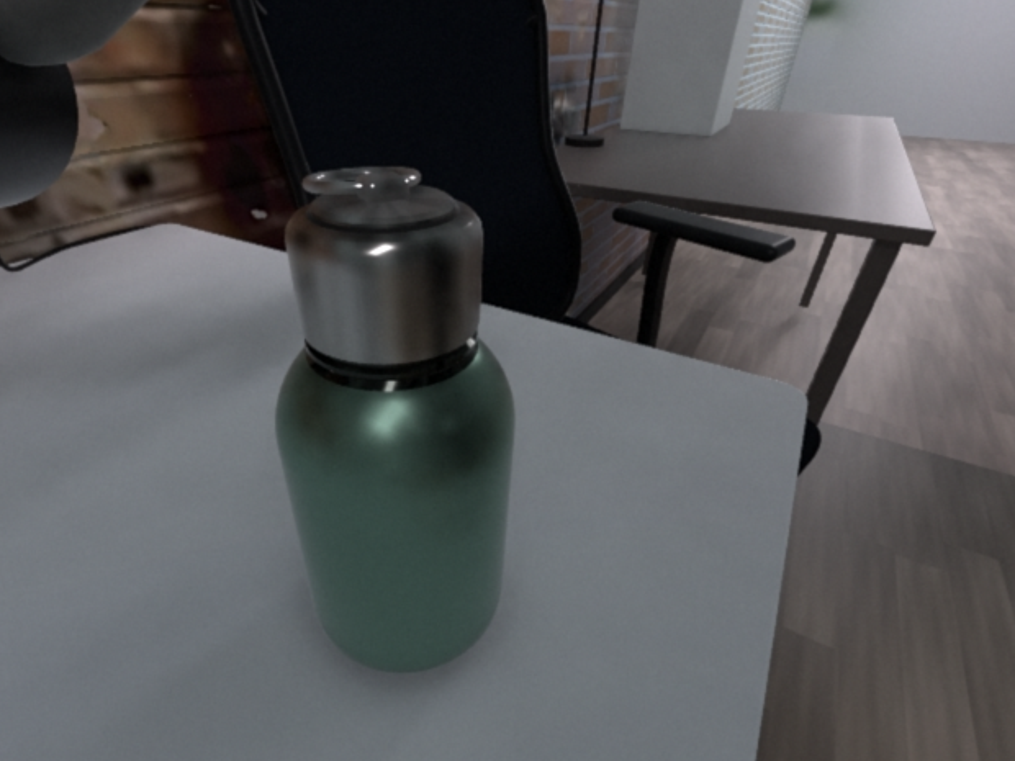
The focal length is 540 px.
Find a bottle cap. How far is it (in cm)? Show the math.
Location: (421, 285)
Edge pixels: (383, 166), (383, 364)
Apparent size = 364 - 166 = 198 px
Actual size ≈ 4.4 cm
Depth = focal length * actual size / apparent size = 540 * 4.4 / 198 = 12.0 cm
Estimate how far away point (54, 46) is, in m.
0.121
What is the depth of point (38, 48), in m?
0.119
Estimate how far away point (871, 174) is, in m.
1.110
